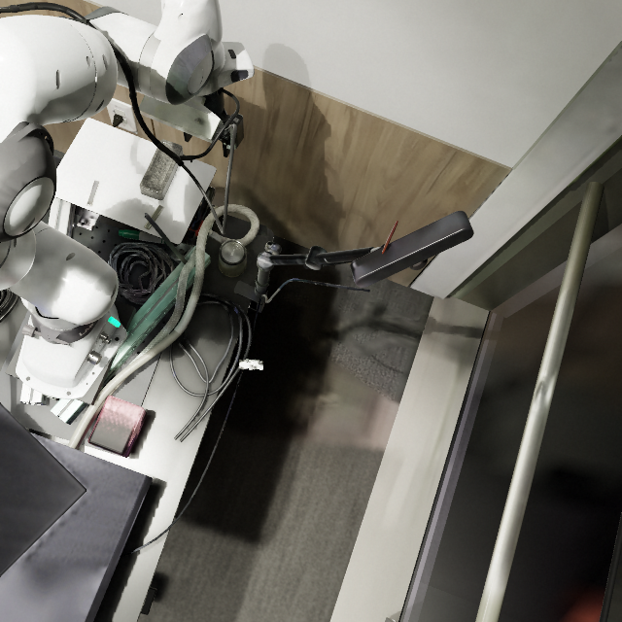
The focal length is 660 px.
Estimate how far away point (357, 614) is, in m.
2.06
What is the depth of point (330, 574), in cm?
208.0
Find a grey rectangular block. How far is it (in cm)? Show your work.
Position in the image: (156, 174)
Edge pixels: (146, 169), (171, 181)
Size in pixels = √((171 − 146)² + (181 − 169)²) = 28 px
Physical size ≈ 5.6 cm
Depth = focal length × physical size ÷ size in pixels = 660 × 5.6 ÷ 28 = 132.0 cm
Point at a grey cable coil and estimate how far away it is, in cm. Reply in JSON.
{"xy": [138, 299], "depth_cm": 134.1}
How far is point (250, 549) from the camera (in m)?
2.07
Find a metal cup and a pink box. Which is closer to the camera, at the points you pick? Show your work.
Metal cup: at (235, 249), depth ≈ 135.7 cm
Pink box: at (112, 433), depth ≈ 121.4 cm
Compare the depths: 121.4 < 135.7
Answer: pink box
